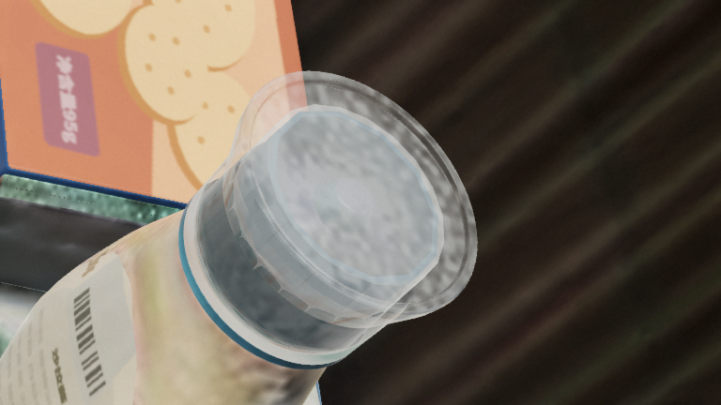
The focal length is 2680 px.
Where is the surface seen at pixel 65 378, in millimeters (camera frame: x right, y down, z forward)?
(-66, 39, 599)

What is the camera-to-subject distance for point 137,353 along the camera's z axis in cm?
57.9

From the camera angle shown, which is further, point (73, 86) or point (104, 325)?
point (73, 86)

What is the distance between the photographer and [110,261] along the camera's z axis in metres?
0.597

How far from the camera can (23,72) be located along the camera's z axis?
66.6 centimetres

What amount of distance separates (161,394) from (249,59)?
159 millimetres

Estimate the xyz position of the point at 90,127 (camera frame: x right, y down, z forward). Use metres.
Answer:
(-0.067, -0.019, 0.669)

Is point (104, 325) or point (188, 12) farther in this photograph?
point (188, 12)

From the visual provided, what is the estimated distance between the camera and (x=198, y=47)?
2.313 feet

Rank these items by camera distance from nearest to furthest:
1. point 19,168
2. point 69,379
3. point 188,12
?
point 69,379
point 19,168
point 188,12

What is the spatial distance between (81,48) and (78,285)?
0.315ft

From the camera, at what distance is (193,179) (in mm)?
678

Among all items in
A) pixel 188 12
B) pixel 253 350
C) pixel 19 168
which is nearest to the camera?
pixel 253 350

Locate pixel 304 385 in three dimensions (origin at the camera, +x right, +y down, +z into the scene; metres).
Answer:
(-0.012, 0.040, 0.579)

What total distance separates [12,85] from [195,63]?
0.059 m

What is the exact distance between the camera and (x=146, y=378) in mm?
578

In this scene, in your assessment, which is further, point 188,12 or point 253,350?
point 188,12

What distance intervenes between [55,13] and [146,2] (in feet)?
0.098

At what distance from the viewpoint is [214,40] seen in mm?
710

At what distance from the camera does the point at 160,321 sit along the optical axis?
57.4 cm

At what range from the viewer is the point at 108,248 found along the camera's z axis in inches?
23.88

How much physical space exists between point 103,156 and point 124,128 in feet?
0.040
